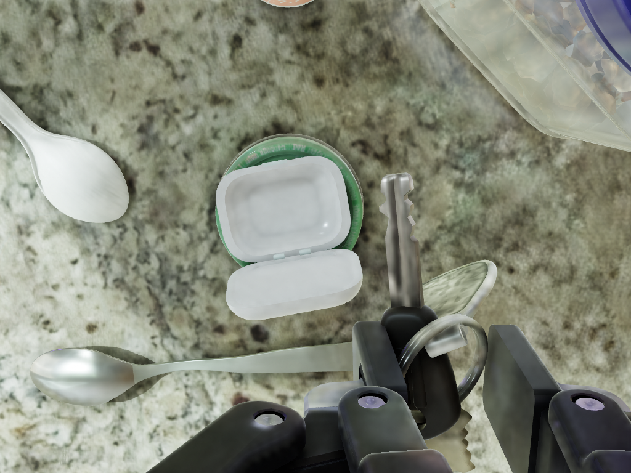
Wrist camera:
Relative to where the hand is now, is the small white case at pixel (284,202) left or right?
From what I can see, left.
left or right to line up w/ the spoon at pixel (85,190)?
Looks like left.
What is the current distance between the fingertips and the metal spoon at pixel (95,372)? Give it in cm.
Looks like 23.7 cm.
